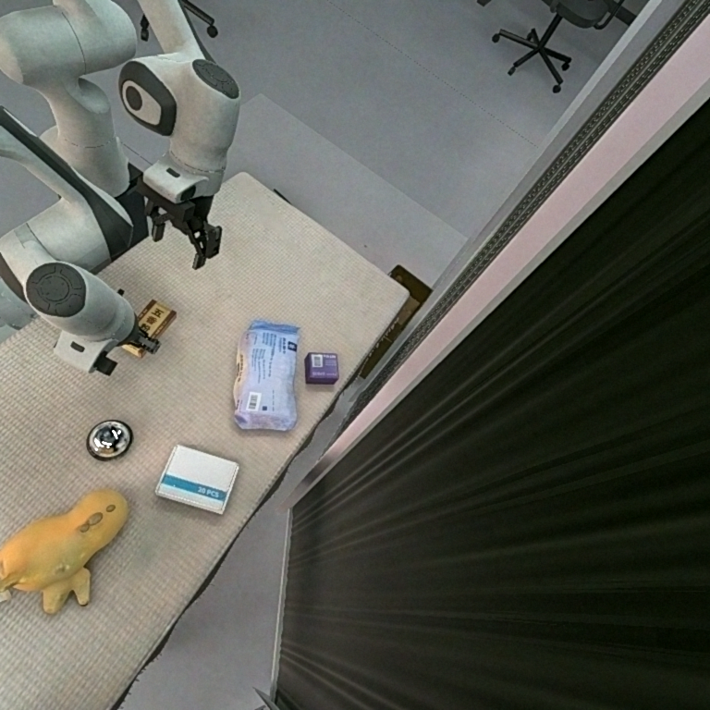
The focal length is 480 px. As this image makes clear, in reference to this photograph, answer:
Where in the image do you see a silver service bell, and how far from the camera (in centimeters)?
(112, 432), 90.6 centimeters

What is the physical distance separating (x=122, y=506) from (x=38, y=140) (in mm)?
583

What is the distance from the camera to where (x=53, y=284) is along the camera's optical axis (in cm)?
61.0

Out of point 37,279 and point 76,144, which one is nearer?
point 37,279

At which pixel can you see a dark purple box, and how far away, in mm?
(320, 368), 1094 mm

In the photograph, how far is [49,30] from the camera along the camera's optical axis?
826 mm

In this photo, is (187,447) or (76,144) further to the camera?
(76,144)

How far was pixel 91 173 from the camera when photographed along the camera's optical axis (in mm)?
1089

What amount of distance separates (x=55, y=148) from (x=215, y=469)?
80.3 cm

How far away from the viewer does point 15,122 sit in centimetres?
55.5

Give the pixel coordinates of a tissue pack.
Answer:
[273,399]

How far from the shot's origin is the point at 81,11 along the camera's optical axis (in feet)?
2.757

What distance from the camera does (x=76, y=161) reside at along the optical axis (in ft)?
3.481

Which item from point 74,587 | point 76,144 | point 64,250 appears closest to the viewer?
point 64,250

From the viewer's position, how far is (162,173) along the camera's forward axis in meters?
0.734

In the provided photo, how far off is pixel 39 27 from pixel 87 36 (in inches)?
2.90

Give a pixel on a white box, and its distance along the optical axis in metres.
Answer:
(184, 464), 0.916 metres

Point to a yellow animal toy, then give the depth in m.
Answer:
[62, 554], 0.758 m

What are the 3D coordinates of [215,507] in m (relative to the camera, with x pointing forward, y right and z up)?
(0.899, -0.260, -0.284)

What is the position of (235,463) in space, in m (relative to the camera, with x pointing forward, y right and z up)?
(0.943, -0.235, -0.213)

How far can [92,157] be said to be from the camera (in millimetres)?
1057

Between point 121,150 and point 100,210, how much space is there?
0.603m
